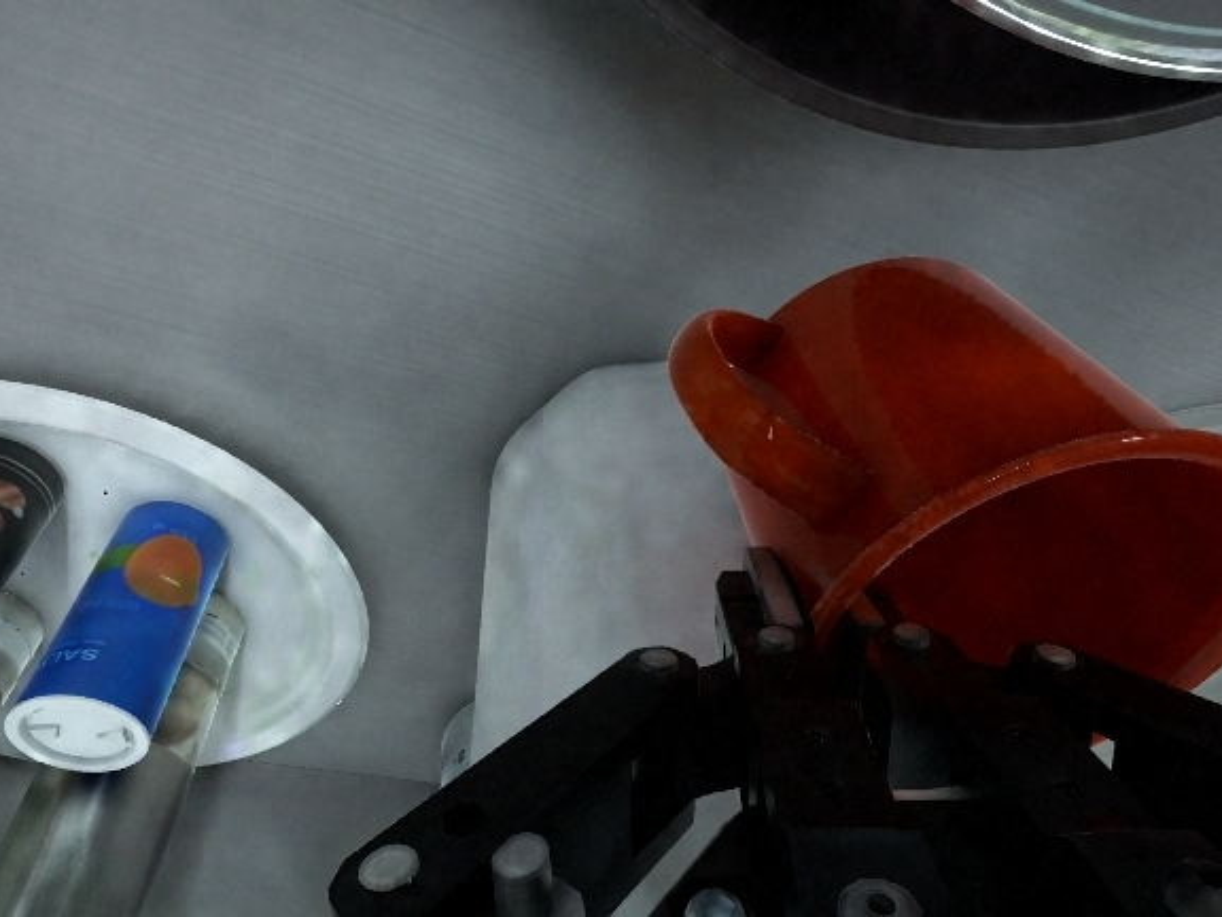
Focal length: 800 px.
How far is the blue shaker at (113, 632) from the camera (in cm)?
26.2
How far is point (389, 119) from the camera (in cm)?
23.2
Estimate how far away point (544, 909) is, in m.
0.081
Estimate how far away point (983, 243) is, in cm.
27.2
